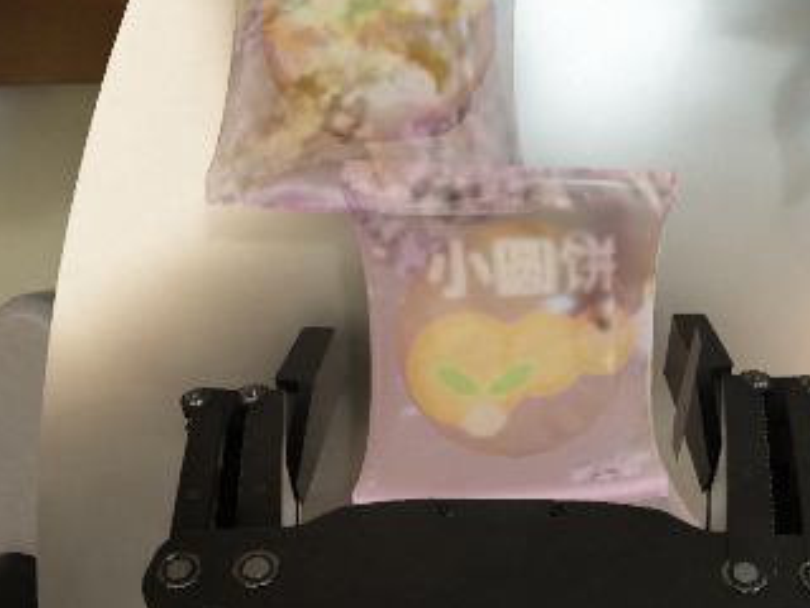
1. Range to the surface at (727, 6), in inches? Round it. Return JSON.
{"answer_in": 7}
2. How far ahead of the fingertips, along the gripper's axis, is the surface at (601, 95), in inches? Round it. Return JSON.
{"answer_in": 2}
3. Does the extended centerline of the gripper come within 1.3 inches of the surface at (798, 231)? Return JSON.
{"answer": false}
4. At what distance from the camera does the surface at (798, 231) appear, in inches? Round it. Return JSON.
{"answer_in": 7}
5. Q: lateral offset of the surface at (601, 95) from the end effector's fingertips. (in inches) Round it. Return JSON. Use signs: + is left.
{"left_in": -1}
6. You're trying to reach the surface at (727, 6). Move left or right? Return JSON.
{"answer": "right"}
